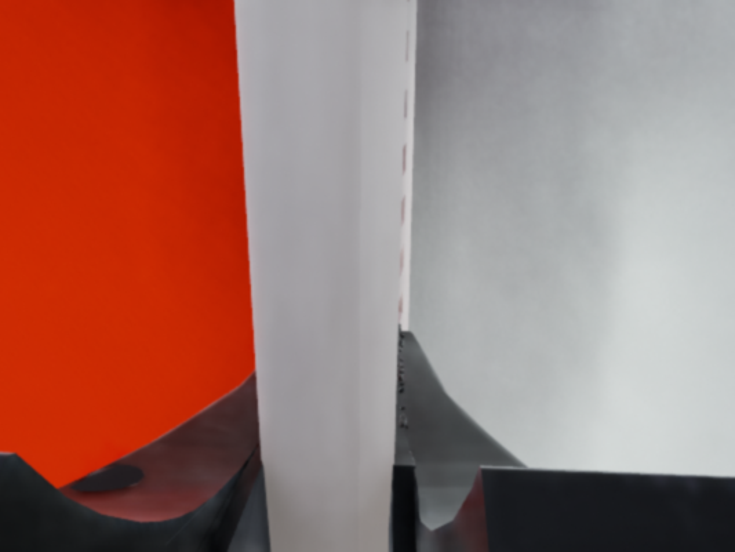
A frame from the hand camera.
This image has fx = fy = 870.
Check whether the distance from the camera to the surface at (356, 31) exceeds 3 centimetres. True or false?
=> True.
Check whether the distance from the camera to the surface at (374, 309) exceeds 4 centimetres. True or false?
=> True.
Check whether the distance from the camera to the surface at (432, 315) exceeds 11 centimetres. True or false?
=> True.
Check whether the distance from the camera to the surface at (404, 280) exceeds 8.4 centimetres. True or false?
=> True.
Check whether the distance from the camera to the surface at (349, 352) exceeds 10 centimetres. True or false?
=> False.
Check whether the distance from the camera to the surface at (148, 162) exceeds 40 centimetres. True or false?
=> False.
